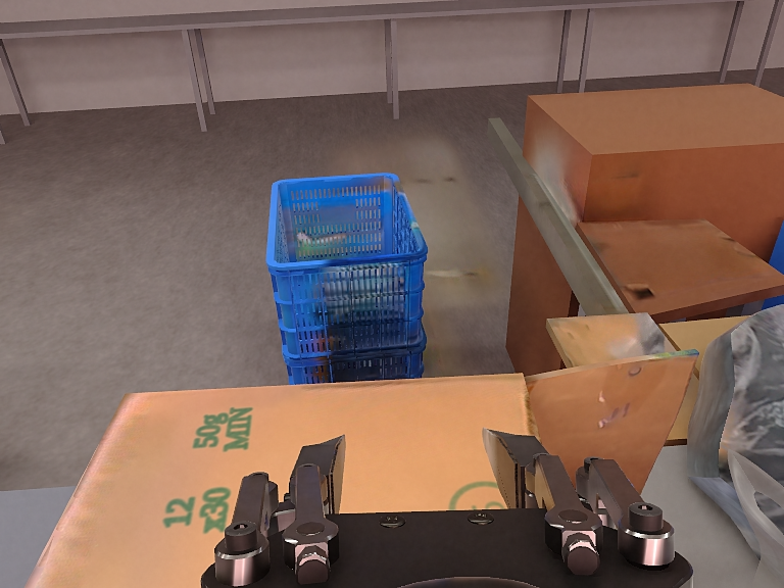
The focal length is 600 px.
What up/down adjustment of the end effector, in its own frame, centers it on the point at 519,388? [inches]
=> The gripper's vertical error to the point at 519,388, expressed in its own frame, is 1.1 in down.
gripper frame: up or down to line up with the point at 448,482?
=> In the tool frame, the vertical direction toward the point at 448,482 is down.
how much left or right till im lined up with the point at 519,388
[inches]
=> For the point at 519,388: 3.4 in to the right.
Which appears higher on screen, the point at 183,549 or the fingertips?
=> In the picture, the fingertips appear higher than the point at 183,549.
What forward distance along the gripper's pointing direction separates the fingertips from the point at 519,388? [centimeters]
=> Estimated 20.1 cm.
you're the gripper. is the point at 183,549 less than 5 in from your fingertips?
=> No
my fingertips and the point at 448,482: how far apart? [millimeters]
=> I'd put it at 151 mm.
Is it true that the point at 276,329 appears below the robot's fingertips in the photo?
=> No.
